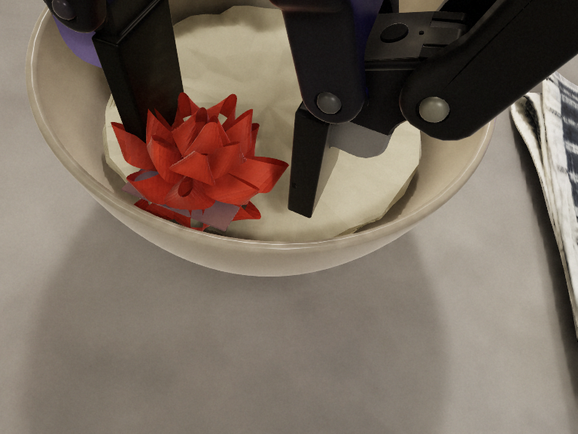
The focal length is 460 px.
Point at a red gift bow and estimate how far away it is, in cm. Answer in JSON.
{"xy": [212, 193], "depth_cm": 12.1}
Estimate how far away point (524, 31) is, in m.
0.06
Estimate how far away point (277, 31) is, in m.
0.20
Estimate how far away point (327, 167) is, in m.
0.12
